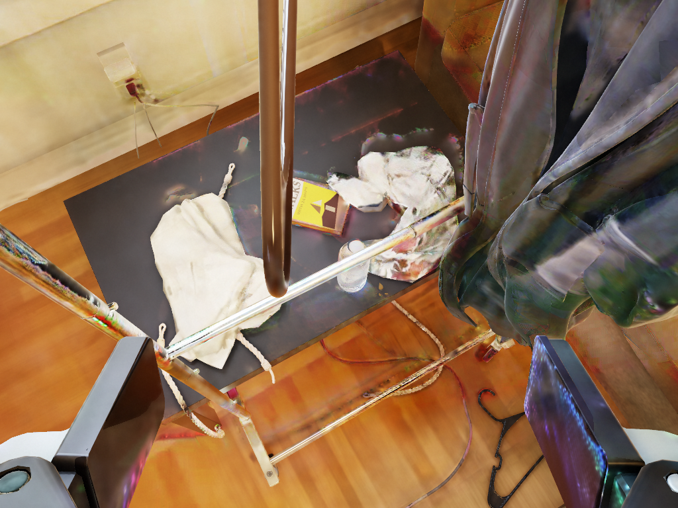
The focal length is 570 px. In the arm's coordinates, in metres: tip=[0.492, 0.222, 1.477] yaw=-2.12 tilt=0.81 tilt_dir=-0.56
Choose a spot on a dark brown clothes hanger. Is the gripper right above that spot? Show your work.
Dark brown clothes hanger: pixel (276, 166)
Going straight down, the gripper lands at: (335, 463)
Error right in the picture ~ -0.020 m
Error up in the picture ~ 0.054 m
Picture right, in the arm's axes = (cos(yaw), sin(yaw)) = (cos(-2.12), sin(-2.12)) = (-0.522, -0.853)
Picture up, in the arm's axes = (-sin(yaw), cos(yaw)) = (0.853, -0.522)
Move = error right * picture right + error up * picture up = -0.020 * (-0.522, -0.853) + 0.054 * (0.853, -0.522) = (0.057, -0.011) m
Goal = tip + move = (0.492, 0.222) + (0.057, -0.011) = (0.549, 0.211) m
Length of the move = sqrt(0.057**2 + (-0.011)**2) = 0.058 m
Lined up (within 0.02 m)? 0.058 >= 0.02, so no
